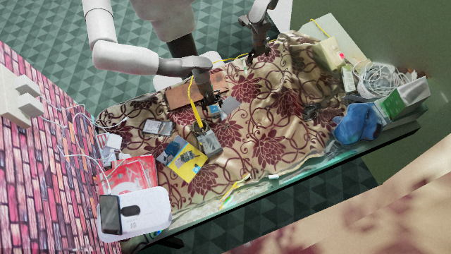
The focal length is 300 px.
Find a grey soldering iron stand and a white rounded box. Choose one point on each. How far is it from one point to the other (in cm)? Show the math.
Grey soldering iron stand: at (207, 142), depth ≈ 121.6 cm
White rounded box: at (140, 207), depth ≈ 101.5 cm
Gap in the image plane ≈ 30.1 cm
Depth gap = 121.6 - 101.5 = 20.1 cm
Total distance = √(gap in the image plane² + depth gap²) = √(30.1² + 20.1²) = 36.2 cm
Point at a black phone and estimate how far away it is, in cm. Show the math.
Pixel: (108, 219)
Edges: (109, 194), (112, 234)
Apparent span = √((112 - 109)² + (234 - 194)²) = 40 px
True span ≈ 13.3 cm
Distance = focal length × true span / apparent span = 300 × 13.3 / 40 = 99.8 cm
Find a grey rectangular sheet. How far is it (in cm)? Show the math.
Pixel: (227, 109)
Edges: (220, 113), (235, 99)
Apparent span = √((235 - 220)² + (113 - 99)²) = 21 px
True span ≈ 9.7 cm
Distance = focal length × true span / apparent span = 300 × 9.7 / 21 = 138.6 cm
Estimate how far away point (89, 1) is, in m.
0.965
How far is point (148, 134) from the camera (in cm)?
133.5
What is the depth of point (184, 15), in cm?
122.1
